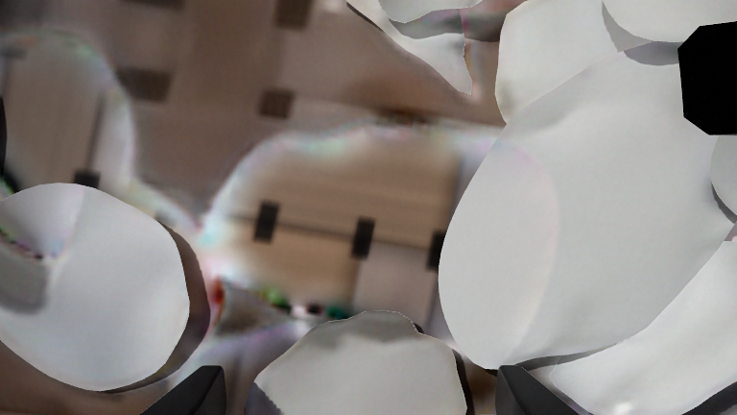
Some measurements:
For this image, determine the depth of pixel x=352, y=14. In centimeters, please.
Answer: Roughly 12.5 cm
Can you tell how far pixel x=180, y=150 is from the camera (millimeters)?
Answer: Roughly 127 mm
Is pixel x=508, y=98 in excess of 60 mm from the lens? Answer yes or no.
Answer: Yes
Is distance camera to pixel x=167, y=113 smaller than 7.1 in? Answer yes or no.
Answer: Yes
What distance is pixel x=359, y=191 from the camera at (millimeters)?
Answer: Roughly 128 mm
